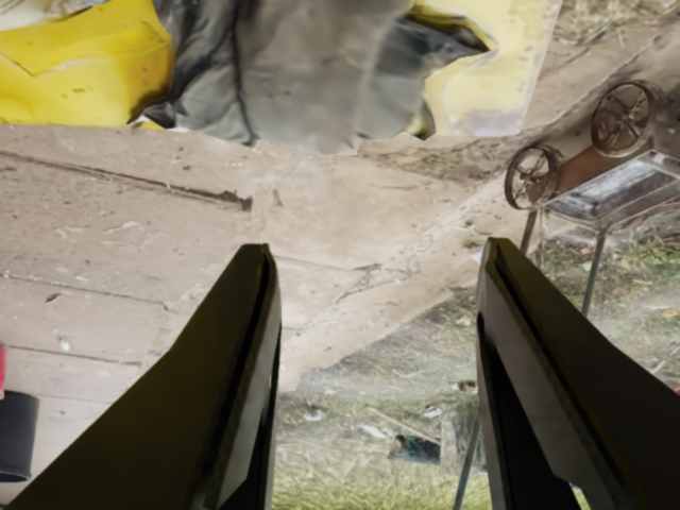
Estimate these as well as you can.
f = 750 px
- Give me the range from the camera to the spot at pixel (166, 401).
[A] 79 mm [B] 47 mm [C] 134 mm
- A
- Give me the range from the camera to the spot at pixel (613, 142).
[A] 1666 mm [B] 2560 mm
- A
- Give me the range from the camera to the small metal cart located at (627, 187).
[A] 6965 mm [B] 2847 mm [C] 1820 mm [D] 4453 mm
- C
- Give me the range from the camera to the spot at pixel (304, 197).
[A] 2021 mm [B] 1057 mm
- A
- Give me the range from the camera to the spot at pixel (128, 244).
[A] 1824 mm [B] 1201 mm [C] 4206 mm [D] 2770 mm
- A
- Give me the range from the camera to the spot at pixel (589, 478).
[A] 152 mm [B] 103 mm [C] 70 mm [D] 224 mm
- C
